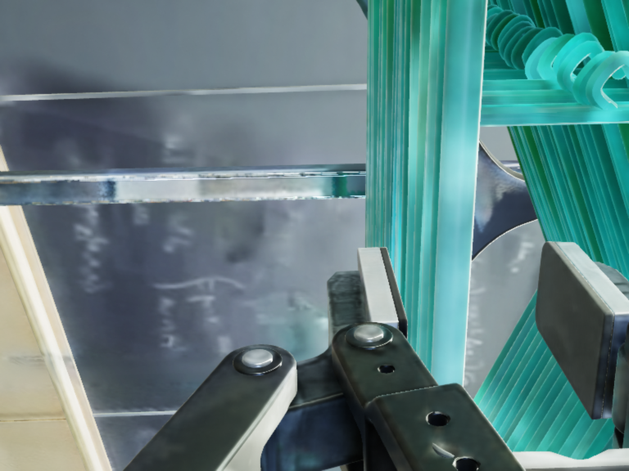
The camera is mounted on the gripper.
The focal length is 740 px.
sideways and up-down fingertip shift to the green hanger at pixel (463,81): Right: 0 centimeters, up: 4 centimeters
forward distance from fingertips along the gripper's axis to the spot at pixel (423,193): 7 centimeters
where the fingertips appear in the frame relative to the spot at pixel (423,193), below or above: Below
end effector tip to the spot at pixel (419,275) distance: 7 centimeters
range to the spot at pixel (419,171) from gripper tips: 7 centimeters
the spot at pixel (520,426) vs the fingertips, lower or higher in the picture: Lower
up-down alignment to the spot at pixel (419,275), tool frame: Down: 3 centimeters
